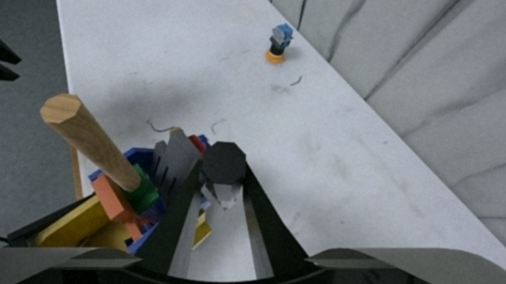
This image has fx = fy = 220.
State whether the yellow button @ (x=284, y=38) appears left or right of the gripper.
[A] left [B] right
[B] right
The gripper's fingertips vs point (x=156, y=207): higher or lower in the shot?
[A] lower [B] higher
[B] higher
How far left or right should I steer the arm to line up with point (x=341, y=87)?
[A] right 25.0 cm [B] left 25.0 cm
[A] right 25.0 cm
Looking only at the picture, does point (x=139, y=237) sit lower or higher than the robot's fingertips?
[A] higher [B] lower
[B] lower
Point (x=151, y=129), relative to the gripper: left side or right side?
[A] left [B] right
[A] left
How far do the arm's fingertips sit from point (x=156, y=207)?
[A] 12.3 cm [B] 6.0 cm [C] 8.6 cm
[C] 8.6 cm
